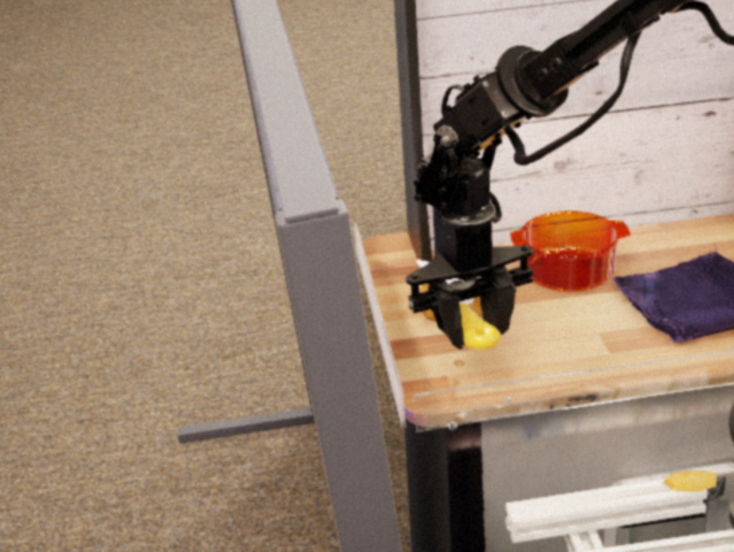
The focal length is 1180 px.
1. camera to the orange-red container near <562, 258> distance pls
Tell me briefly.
Approximately 101.2 cm.
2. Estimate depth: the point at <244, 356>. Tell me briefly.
192.8 cm, roughly.
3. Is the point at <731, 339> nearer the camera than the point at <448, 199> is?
no
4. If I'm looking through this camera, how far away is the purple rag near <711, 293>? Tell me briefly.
About 99.8 cm.
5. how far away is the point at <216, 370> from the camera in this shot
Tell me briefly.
Depth: 190.0 cm.
